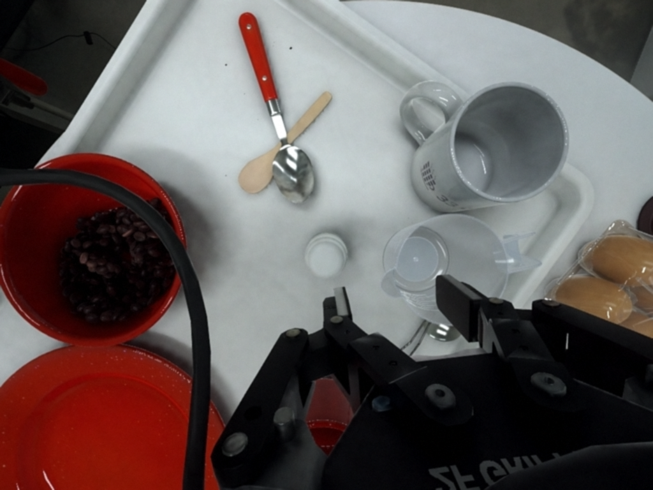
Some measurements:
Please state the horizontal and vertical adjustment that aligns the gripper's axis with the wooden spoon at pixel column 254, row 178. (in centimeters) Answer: 10.6 centimeters left and 6.7 centimeters up
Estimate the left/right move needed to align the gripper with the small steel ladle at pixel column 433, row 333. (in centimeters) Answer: 7.7 centimeters right
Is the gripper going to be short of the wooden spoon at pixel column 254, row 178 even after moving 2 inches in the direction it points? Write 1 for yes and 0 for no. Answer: 1
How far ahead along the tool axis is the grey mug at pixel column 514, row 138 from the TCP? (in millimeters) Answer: 86 millimeters
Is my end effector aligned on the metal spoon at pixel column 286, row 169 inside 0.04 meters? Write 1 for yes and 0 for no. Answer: 0
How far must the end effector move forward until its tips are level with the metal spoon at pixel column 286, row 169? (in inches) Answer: 5.4 inches
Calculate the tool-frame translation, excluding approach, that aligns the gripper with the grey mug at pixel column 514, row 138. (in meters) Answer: 0.122 meters right and 0.100 meters up
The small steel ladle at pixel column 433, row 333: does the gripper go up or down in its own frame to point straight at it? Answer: down
